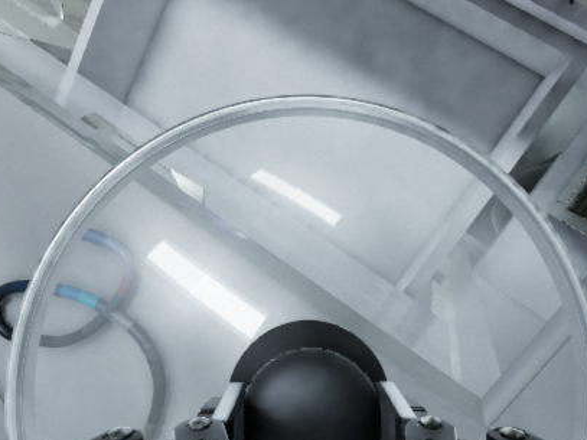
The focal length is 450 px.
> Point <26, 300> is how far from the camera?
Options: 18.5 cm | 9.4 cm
18.5 cm
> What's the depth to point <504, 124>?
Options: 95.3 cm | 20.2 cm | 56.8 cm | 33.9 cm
56.8 cm
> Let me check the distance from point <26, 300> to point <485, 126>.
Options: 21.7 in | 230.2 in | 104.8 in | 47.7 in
21.7 in
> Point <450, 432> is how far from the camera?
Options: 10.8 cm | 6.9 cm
10.8 cm
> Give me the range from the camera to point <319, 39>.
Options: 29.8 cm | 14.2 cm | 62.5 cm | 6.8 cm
62.5 cm
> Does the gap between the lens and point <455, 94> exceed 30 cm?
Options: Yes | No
Yes
